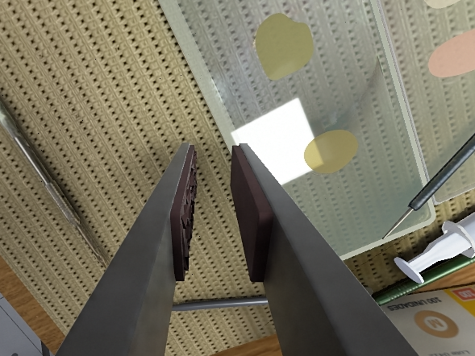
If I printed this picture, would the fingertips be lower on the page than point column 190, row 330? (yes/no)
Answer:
no
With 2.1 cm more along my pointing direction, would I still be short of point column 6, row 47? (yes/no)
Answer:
yes
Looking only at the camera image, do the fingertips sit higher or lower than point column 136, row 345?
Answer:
higher
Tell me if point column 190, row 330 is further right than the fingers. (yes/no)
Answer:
no
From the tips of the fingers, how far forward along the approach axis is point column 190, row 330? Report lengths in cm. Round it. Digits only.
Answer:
1
